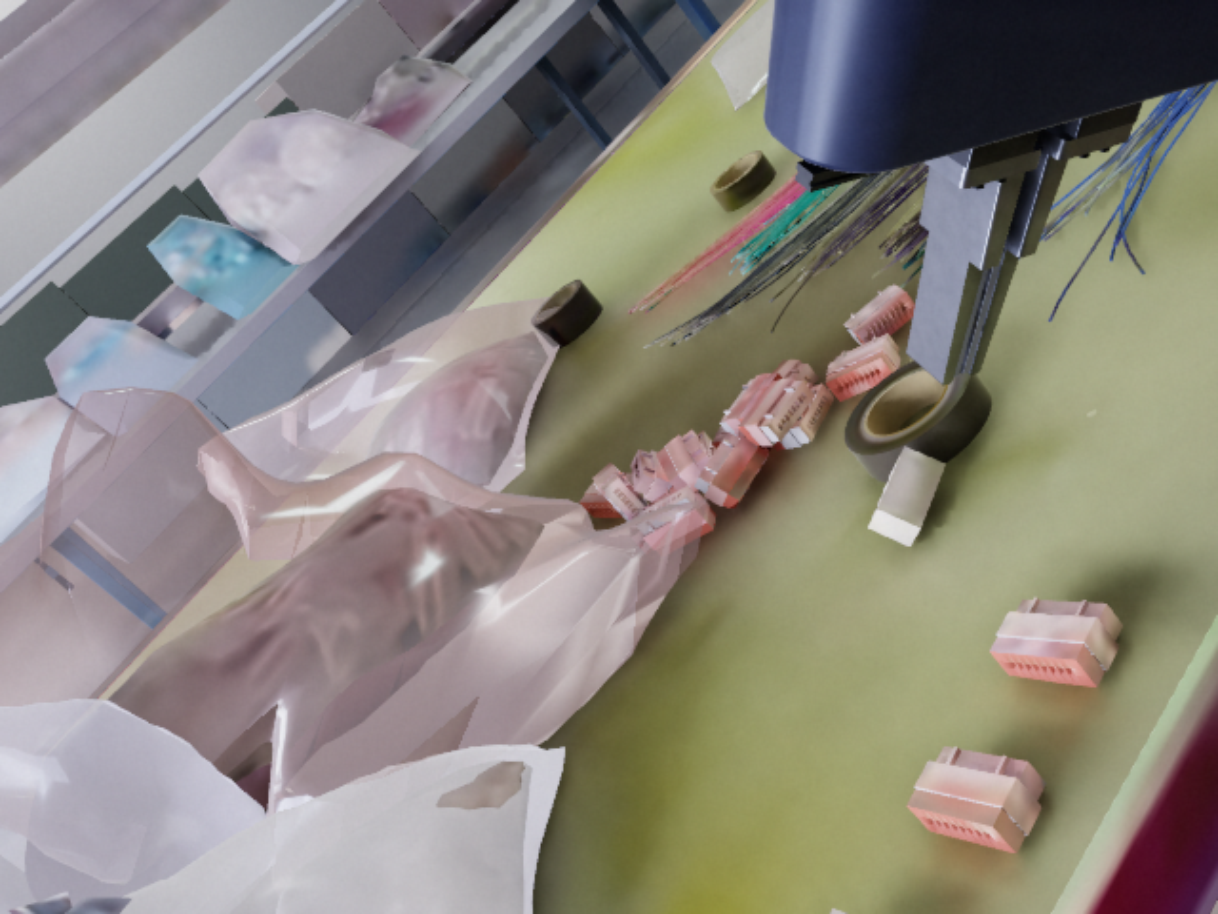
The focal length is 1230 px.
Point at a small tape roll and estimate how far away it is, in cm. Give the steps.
Location: (739, 191)
Edges: (717, 201), (768, 161)
Apparent size = √((768 - 717)² + (201 - 161)²) = 65 px
Actual size ≈ 4.6 cm
Distance = focal length · actual size / apparent size = 1230 · 4.6 / 65 = 87.0 cm
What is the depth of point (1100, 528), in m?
0.395
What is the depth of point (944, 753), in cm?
35.2
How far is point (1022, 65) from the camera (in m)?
0.305
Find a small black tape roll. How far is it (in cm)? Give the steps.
Location: (566, 324)
Edges: (546, 335), (589, 291)
Apparent size = √((589 - 546)² + (335 - 291)²) = 62 px
Actual size ≈ 4.6 cm
Distance = focal length · actual size / apparent size = 1230 · 4.6 / 62 = 91.3 cm
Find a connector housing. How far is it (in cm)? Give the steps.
Location: (971, 808)
Edges: (917, 780), (1039, 812)
Apparent size = √((1039 - 917)² + (812 - 780)²) = 126 px
Actual size ≈ 3.4 cm
Distance = focal length · actual size / apparent size = 1230 · 3.4 / 126 = 33.2 cm
